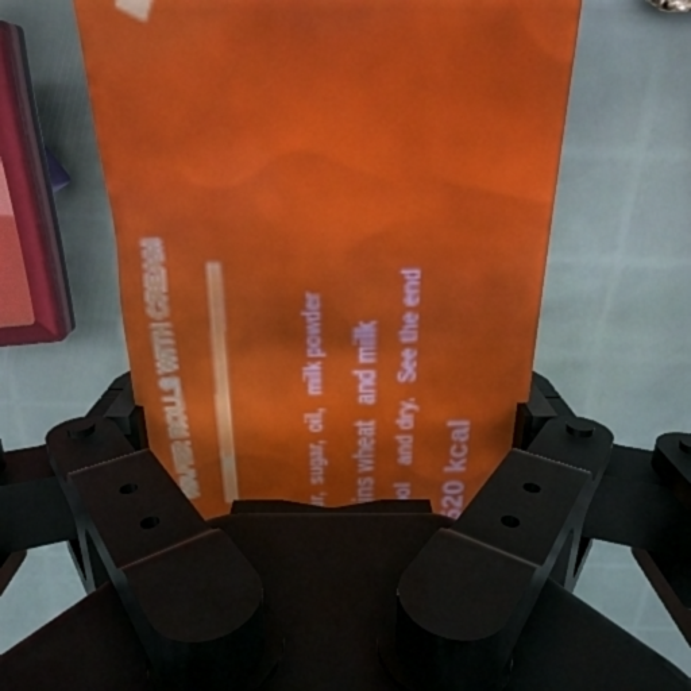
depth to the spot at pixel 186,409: 12.0 cm
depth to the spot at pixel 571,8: 9.6 cm
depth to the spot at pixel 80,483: 8.4 cm
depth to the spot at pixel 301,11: 9.5 cm
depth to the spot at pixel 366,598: 7.3 cm
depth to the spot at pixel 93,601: 7.2 cm
